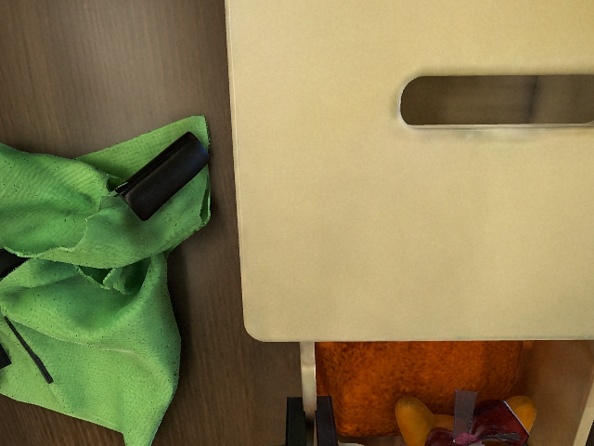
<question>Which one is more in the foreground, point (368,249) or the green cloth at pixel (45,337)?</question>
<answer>Point (368,249)</answer>
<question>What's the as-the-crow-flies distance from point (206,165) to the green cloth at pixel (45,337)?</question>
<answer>14.2 centimetres</answer>
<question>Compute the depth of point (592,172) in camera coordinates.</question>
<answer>11.5 centimetres</answer>
